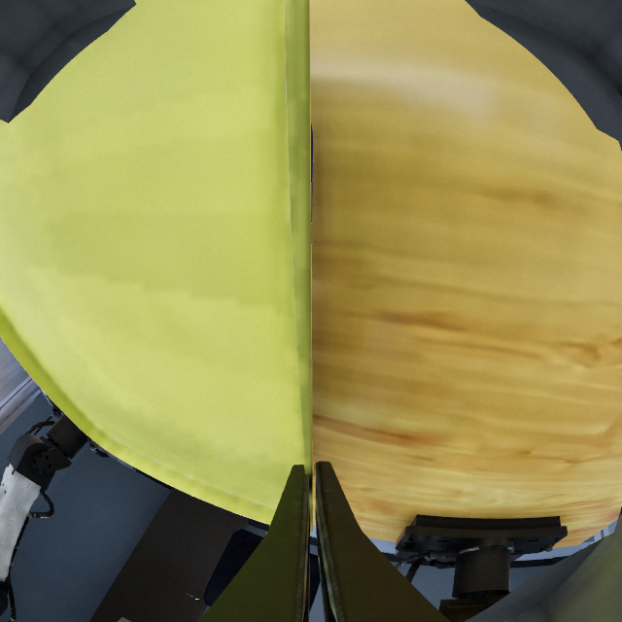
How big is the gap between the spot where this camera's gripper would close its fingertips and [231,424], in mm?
33

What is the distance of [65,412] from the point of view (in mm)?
190

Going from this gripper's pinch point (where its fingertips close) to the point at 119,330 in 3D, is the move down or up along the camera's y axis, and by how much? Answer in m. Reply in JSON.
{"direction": "up", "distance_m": 0.047}

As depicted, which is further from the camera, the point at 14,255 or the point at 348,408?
the point at 348,408

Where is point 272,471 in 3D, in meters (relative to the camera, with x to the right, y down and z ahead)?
(-0.018, 0.074, 0.129)

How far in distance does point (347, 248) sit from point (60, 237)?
0.121m

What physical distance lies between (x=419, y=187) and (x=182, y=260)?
107 mm

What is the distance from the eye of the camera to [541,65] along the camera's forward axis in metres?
0.074

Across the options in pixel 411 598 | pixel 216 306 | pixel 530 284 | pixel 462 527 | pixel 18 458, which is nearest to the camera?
pixel 411 598

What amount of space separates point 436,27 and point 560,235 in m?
0.108

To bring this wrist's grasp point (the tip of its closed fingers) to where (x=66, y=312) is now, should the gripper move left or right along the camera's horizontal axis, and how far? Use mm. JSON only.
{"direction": "left", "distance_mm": 92}

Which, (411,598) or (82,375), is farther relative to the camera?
(82,375)

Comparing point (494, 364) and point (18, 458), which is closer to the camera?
point (494, 364)

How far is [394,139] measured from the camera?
0.376ft

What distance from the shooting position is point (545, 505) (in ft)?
0.691

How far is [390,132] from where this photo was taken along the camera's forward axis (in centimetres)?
11.4

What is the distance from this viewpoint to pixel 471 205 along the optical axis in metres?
0.118

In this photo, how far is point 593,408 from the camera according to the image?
0.144m

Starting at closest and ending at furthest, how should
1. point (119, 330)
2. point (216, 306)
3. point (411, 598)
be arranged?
1. point (411, 598)
2. point (216, 306)
3. point (119, 330)

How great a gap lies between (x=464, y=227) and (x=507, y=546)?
32.2 cm

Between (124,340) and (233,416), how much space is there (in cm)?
4.4

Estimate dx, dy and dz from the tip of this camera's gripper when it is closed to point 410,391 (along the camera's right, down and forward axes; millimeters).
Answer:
(62, -4, 88)

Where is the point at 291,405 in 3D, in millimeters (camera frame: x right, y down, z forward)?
(-5, 26, 82)

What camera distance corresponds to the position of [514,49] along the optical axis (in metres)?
0.075

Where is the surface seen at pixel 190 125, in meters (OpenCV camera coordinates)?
(-0.018, -0.028, 0.039)

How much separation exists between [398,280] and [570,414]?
16.2 centimetres

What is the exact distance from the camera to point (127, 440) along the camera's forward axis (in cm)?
20.1
